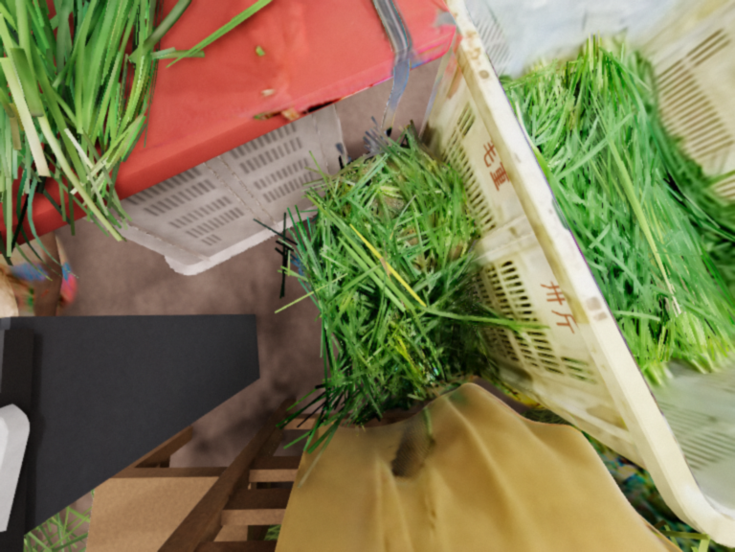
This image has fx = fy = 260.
As the crow flies, the red work board located at (x=238, y=77) to point (x=203, y=471) is 526 mm.
The estimated depth of the red work board located at (x=238, y=77) from the camera is 263 mm.
In camera coordinates, point (x=100, y=540) has a depth of 357 mm.
